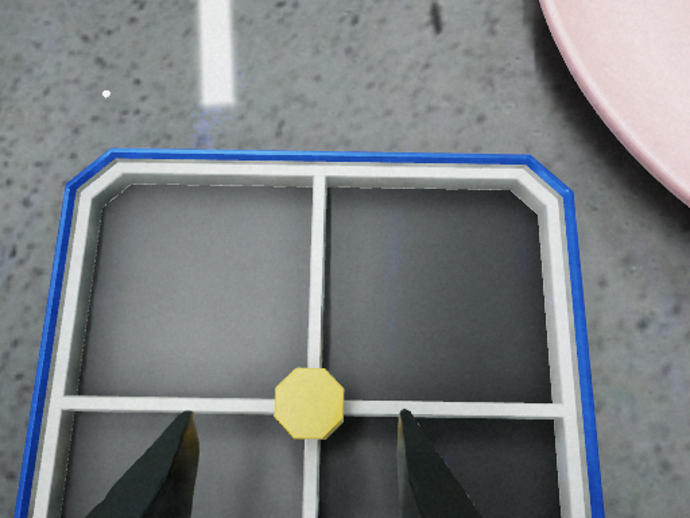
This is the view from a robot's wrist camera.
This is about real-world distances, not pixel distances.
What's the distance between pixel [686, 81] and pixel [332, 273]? approximately 13.4 cm
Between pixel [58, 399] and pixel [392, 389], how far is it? approximately 7.1 cm
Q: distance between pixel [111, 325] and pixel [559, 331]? approximately 10.0 cm
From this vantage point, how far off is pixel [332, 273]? approximately 14.4 cm
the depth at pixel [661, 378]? approximately 17.6 cm
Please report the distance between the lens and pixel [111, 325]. approximately 14.1 cm
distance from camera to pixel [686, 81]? approximately 19.4 cm
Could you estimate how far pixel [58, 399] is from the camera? approximately 13.0 cm
